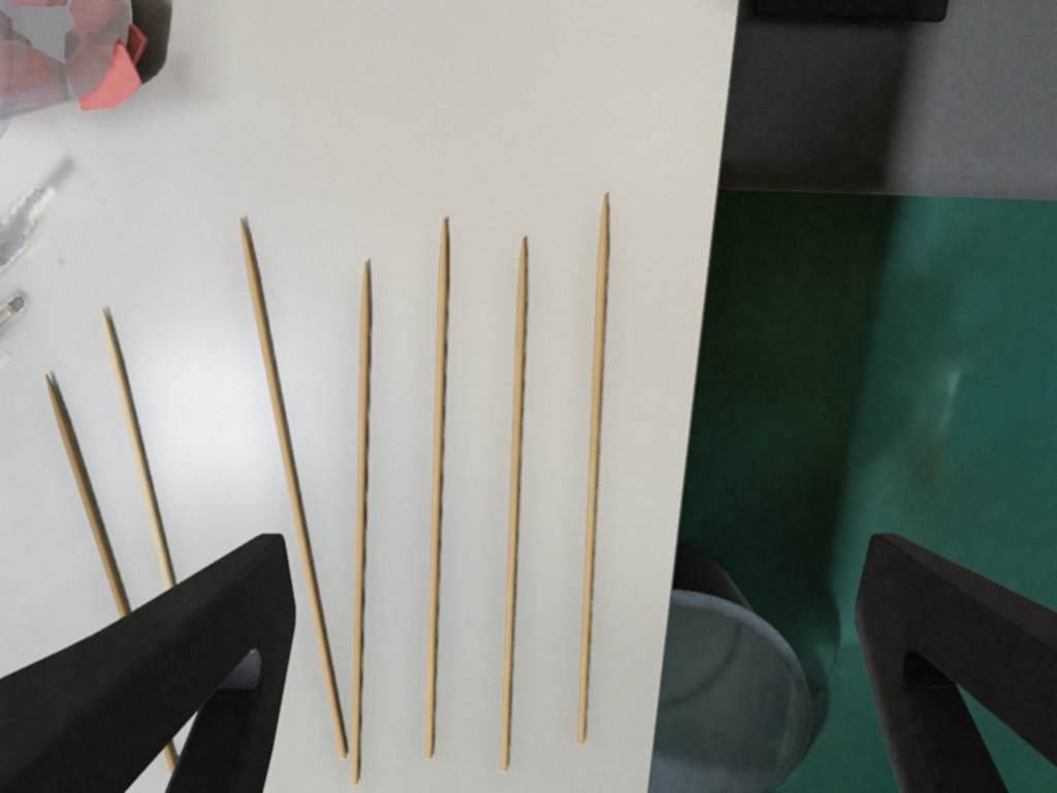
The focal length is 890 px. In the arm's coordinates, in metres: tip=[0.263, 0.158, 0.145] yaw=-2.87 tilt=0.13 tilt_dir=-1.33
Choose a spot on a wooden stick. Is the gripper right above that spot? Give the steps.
Wooden stick: pixel (264, 338)
Going straight down, the gripper lands at: (547, 281)
Offset right in the image ≈ -0.083 m
Offset up in the image ≈ -0.016 m
Image right, in the arm's axes = (cos(yaw), sin(yaw)) = (cos(-2.87), sin(-2.87)) = (-0.963, -0.268)
Image up, in the arm's axes = (-sin(yaw), cos(yaw)) = (0.268, -0.963)
Move = offset right × image right + offset up × image up = -0.083 × (-0.963, -0.268) + (-0.016) × (0.268, -0.963) = (0.076, 0.038) m
Goal = tip + move = (0.263, 0.158) + (0.076, 0.038) = (0.339, 0.196) m
Length of the move = √(0.076² + 0.038²) = 0.085 m
Lined up (within 0.02 m)? 0.085 ≥ 0.02, so no
